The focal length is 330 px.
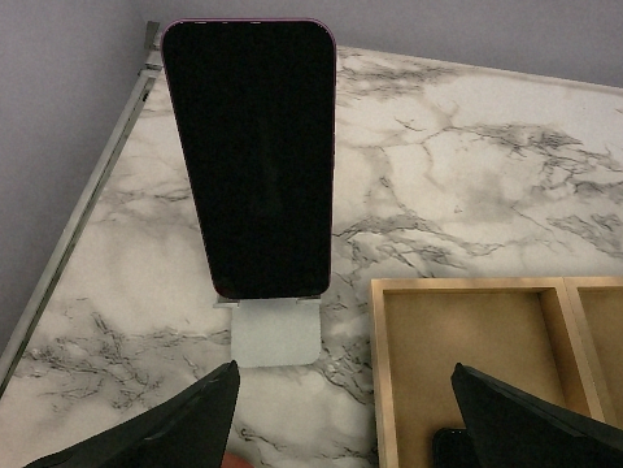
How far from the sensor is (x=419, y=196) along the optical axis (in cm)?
30.2

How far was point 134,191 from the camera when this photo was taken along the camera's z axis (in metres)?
0.302

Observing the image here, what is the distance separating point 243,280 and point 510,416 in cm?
14.5

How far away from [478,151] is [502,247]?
0.323 feet

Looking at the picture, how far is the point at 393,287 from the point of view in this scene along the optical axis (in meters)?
0.244

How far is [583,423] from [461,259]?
0.712 ft

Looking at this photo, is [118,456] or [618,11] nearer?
[118,456]

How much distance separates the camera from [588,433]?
70 mm

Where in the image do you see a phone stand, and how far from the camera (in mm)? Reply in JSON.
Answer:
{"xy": [265, 336], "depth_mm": 249}

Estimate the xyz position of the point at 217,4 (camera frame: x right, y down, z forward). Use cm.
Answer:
(-10.1, -24.6, 35.8)

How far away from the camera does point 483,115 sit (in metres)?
0.336

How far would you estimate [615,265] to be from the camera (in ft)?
0.917

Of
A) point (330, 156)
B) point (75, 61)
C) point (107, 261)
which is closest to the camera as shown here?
point (330, 156)

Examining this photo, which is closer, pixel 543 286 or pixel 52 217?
pixel 543 286

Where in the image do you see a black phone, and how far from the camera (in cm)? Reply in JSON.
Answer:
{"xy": [226, 78], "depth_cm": 13.9}

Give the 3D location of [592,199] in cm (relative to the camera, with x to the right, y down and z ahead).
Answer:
(25.9, -3.2, 30.2)

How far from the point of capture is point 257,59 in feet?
0.444

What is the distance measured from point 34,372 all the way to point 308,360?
0.202 metres

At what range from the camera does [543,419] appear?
0.258 feet
